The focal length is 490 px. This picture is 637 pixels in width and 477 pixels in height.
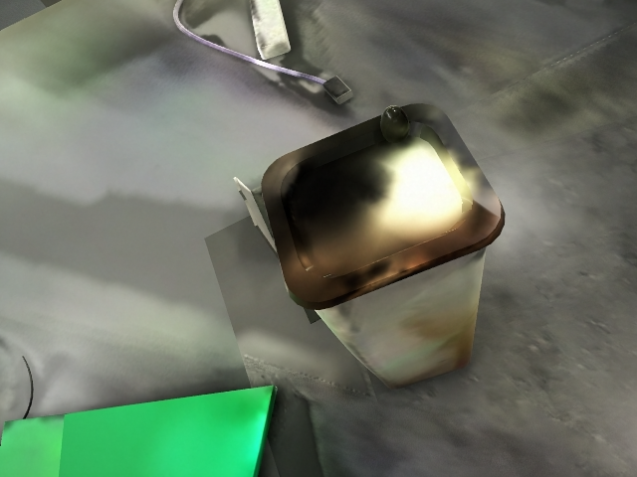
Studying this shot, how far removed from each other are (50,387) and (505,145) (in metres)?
0.66

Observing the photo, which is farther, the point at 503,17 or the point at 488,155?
the point at 503,17

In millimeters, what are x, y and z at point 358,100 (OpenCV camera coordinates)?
(60, -206, 731)

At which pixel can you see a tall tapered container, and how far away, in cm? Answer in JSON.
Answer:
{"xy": [324, 201], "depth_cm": 30.7}

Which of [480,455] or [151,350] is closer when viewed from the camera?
[480,455]

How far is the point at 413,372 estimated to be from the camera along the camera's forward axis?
465 mm

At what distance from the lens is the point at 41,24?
109.9 cm

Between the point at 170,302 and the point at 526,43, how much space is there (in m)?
0.61

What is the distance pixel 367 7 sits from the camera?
2.720ft

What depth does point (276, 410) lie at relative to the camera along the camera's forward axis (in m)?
0.54

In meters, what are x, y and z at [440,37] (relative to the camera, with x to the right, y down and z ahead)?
(0.187, -0.309, 0.750)

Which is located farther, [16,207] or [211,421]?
[16,207]

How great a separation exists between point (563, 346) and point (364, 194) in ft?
1.06

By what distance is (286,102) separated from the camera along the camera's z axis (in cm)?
77.0

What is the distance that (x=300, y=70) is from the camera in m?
0.80

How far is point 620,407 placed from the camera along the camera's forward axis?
1.496 ft

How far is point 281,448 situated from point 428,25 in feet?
2.13

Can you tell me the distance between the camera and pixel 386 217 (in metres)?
0.29
